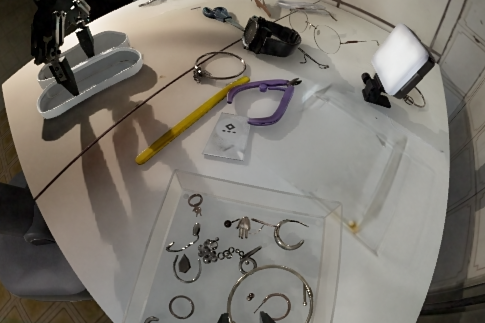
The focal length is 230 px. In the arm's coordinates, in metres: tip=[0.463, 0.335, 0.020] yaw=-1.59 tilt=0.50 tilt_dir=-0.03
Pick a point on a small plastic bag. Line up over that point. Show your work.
Small plastic bag: at (233, 137)
Spot straight below the gripper: (239, 309)
Offset right in the image ≈ -0.003 m
Offset up in the image ≈ 0.148 m
Image right, in the arm's axes = (cos(yaw), sin(yaw)) = (cos(-1.59), sin(-1.59)) = (-0.019, -1.000)
Image up, in the arm's axes = (-sin(yaw), cos(yaw)) = (1.000, -0.019)
Move = offset right · image right + offset up · image up = -0.003 · (-0.019, -1.000) + 0.148 · (1.000, -0.019) = (0.148, 0.000) m
Goal = tip + move = (0.463, 0.335) + (0.148, 0.000) = (0.611, 0.335) m
Length of the move = √(0.148² + 0.000²) = 0.148 m
Lined up before moving (within 0.02 m)? 0.148 ≥ 0.02, so no
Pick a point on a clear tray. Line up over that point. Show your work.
Clear tray: at (311, 267)
Spot straight below the gripper: (239, 309)
Offset right in the image ≈ 0.054 m
Offset up in the image ≈ 0.028 m
Image right, in the arm's axes = (cos(yaw), sin(yaw)) = (cos(-1.59), sin(-1.59)) = (-0.019, -1.000)
Image up, in the arm's axes = (-sin(yaw), cos(yaw)) = (1.000, -0.019)
Move = offset right · image right + offset up · image up = 0.054 · (-0.019, -1.000) + 0.028 · (1.000, -0.019) = (0.027, -0.055) m
Goal = tip + move = (0.463, 0.335) + (0.027, -0.055) = (0.490, 0.280) m
Length of the move = √(0.027² + (-0.055)²) = 0.061 m
Lined up before moving (within 0.02 m)? 0.061 ≥ 0.02, so no
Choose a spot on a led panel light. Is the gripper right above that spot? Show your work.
Led panel light: at (406, 60)
Spot straight below the gripper: (239, 309)
Offset right in the image ≈ 0.181 m
Offset up in the image ≈ 0.198 m
Image right, in the arm's axes = (cos(yaw), sin(yaw)) = (cos(-1.59), sin(-1.59)) = (-0.019, -1.000)
Image up, in the arm's axes = (-sin(yaw), cos(yaw)) = (1.000, -0.019)
Move = offset right · image right + offset up · image up = 0.181 · (-0.019, -1.000) + 0.198 · (1.000, -0.019) = (0.195, -0.185) m
Goal = tip + move = (0.463, 0.335) + (0.195, -0.185) = (0.658, 0.150) m
Length of the move = √(0.195² + (-0.185)²) = 0.269 m
Lined up (within 0.02 m)? 0.269 ≥ 0.02, so no
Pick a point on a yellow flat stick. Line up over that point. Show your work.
Yellow flat stick: at (177, 127)
Spot straight below the gripper: (239, 309)
Offset right in the image ≈ -0.057 m
Offset up in the image ≈ 0.160 m
Image right, in the arm's axes = (cos(yaw), sin(yaw)) = (cos(-1.59), sin(-1.59)) = (-0.019, -1.000)
Image up, in the arm's axes = (-sin(yaw), cos(yaw)) = (1.000, -0.019)
Move = offset right · image right + offset up · image up = -0.057 · (-0.019, -1.000) + 0.160 · (1.000, -0.019) = (0.161, 0.054) m
Goal = tip + move = (0.463, 0.335) + (0.161, 0.054) = (0.624, 0.389) m
Length of the move = √(0.161² + 0.054²) = 0.170 m
Lined up before moving (within 0.02 m)? 0.170 ≥ 0.02, so no
